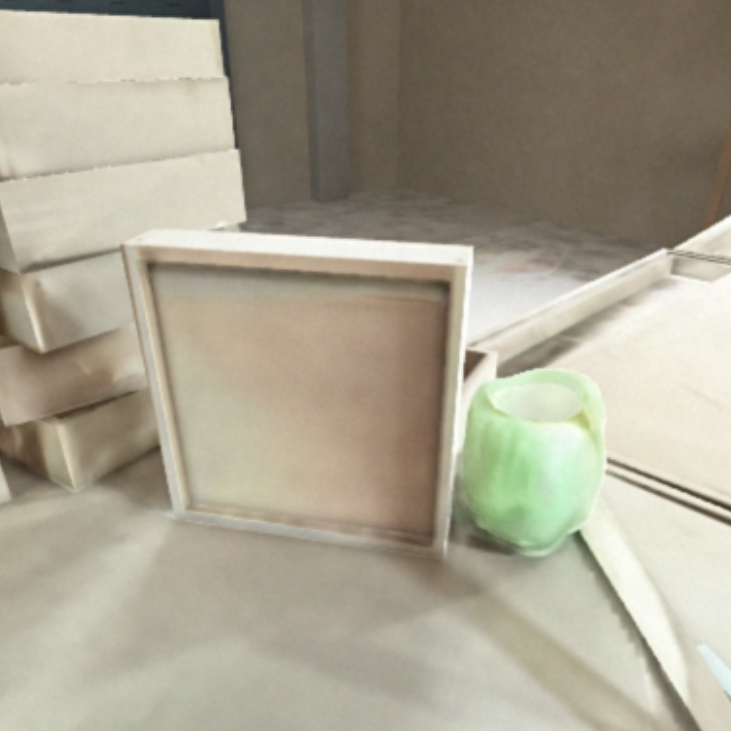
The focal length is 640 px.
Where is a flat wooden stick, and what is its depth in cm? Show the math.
Position in the image: (635, 580)
Opposite edges: (654, 659), (690, 636)
Size in the image = sqrt((690 - 654)^2 + (659 - 636)^2) = 43 px
Actual size: about 2.5 cm
Distance from the camera = focal length * actual size / size in the image = 640 * 2.5 / 43 = 37.2 cm
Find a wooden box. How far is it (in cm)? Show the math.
Position in the image: (284, 361)
Opposite edges: (145, 375), (459, 402)
Size in the image = sqrt((459 - 145)^2 + (402 - 375)^2) = 315 px
Actual size: about 20.2 cm
Distance from the camera = focal length * actual size / size in the image = 640 * 20.2 / 315 = 41.0 cm
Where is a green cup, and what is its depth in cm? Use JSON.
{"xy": [536, 446], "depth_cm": 39.2}
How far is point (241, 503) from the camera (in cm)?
46.7
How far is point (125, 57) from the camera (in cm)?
43.4
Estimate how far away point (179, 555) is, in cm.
43.9
